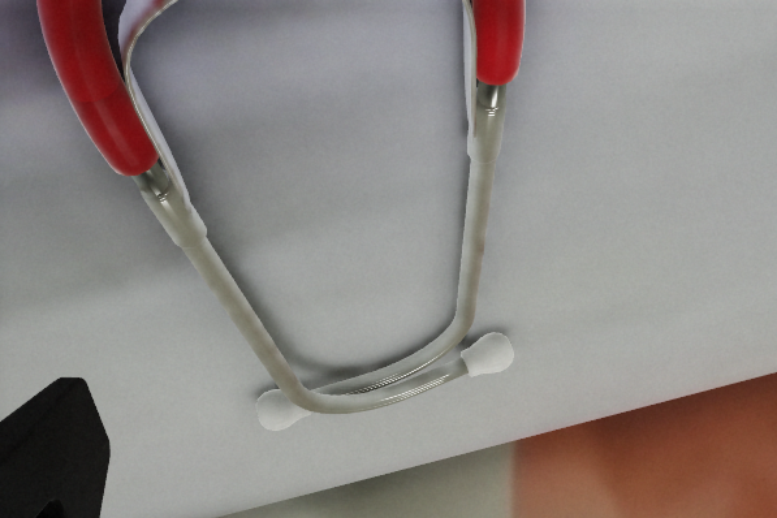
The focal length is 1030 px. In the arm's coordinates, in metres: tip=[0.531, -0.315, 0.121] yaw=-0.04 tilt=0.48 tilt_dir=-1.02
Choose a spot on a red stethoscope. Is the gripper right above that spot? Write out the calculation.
Red stethoscope: pixel (133, 149)
Where the gripper would land: (332, 6)
Gap right in the image ≈ -0.036 m
Gap up in the image ≈ -0.011 m
Image right, in the arm's axes = (cos(yaw), sin(yaw)) = (cos(-0.04), sin(-0.04)) = (0.999, -0.040)
Image up, in the arm's axes = (-sin(yaw), cos(yaw)) = (0.040, 0.999)
Move = gap right × image right + gap up × image up = -0.036 × (0.999, -0.040) + (-0.011) × (0.040, 0.999) = (-0.036, -0.010) m
New position = tip + move = (0.531, -0.315) + (-0.036, -0.010) = (0.495, -0.325) m
Distance to move = √((-0.036)² + (-0.010)²) = 0.037 m
Lined up (within 0.02 m)? 0.037 ≥ 0.02, so no
